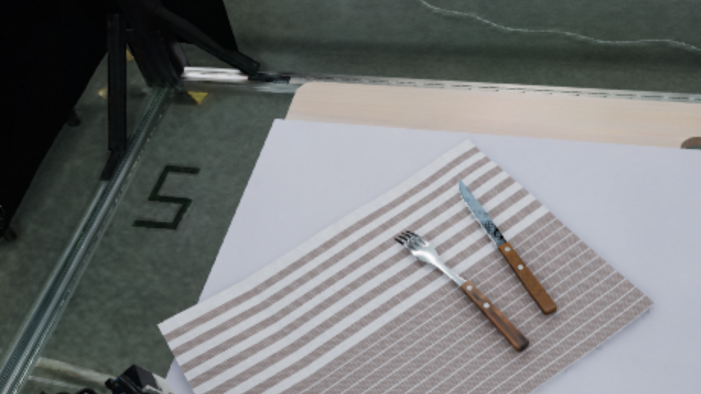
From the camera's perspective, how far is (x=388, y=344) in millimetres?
758

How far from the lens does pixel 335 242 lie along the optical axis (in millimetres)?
848

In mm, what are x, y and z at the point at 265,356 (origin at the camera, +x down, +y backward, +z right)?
(173, -767, -92)

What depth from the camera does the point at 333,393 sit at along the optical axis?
73.4 centimetres

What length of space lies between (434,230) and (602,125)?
279mm

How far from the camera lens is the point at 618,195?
830 millimetres

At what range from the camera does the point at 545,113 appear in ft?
3.13

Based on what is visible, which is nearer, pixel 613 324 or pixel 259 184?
pixel 613 324

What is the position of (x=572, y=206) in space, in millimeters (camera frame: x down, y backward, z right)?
(11, -831, 260)

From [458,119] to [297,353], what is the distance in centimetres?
39.9

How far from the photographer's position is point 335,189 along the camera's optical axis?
90.2 cm

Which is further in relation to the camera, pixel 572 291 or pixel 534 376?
pixel 572 291

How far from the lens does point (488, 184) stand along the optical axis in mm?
862

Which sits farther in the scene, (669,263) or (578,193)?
(578,193)

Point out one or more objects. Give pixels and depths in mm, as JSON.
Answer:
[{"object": "fork", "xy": [429, 256], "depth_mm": 802}, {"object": "steak knife", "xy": [523, 271], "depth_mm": 775}]

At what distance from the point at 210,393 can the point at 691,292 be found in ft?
1.69

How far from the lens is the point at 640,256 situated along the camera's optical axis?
778mm

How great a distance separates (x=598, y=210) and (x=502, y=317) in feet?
0.61
